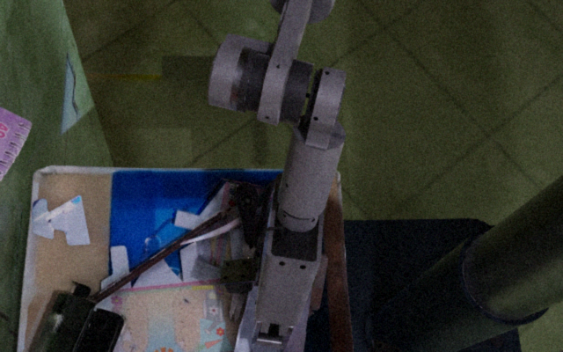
If I'm looking through this camera, how far away is the paper strip seen at 238,222?
Answer:
78.7 cm
Give me the range from the camera to the paper scraps seen at 73,216.
Answer:
79.1 cm
i need the depth for the spot at pixel 414,139
Answer:
205.3 cm
Tell me if the spot at pixel 356,150 is farther away than the spot at pixel 277,301. True or false?
Answer:
true
does the camera sit more than 40 cm from the spot at pixel 257,348
True or false?
Answer:
true
